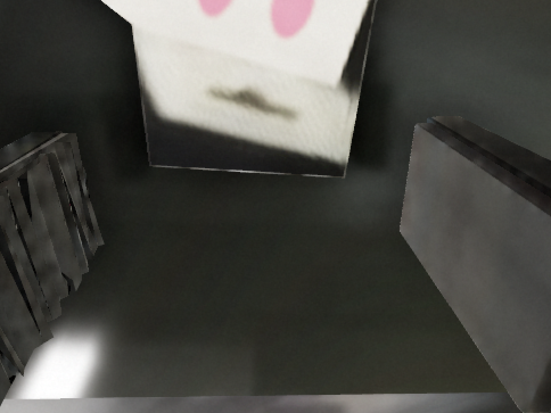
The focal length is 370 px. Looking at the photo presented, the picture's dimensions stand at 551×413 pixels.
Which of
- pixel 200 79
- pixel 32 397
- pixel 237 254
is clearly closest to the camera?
pixel 200 79

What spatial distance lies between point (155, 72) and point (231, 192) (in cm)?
3.8

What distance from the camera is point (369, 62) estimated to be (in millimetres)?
91

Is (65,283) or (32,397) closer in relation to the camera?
(65,283)

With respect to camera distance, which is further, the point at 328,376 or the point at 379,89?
the point at 328,376

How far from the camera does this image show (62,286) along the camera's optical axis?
70 millimetres

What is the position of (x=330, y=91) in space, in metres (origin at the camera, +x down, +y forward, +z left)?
(-0.028, 0.091, -0.014)

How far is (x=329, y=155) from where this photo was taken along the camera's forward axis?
0.324ft

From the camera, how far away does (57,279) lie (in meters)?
0.069

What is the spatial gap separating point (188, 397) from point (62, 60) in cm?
12.6

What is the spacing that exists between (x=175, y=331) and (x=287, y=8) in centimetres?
10.7

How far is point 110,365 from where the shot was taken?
0.445 feet

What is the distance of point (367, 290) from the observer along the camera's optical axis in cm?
12.6

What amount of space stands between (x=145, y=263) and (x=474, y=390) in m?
0.136

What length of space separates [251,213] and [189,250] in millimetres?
23

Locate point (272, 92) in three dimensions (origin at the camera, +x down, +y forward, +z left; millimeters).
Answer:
(-28, 89, 1)

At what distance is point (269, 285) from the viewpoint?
123 millimetres

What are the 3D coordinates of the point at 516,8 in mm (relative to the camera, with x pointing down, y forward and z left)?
(-47, 88, -57)

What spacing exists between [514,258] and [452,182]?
0.059 feet

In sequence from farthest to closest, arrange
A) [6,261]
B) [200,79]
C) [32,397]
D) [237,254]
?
[32,397] → [237,254] → [200,79] → [6,261]

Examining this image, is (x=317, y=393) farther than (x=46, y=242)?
Yes

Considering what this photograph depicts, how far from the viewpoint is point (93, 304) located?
0.122 m

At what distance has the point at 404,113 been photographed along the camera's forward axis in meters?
0.098
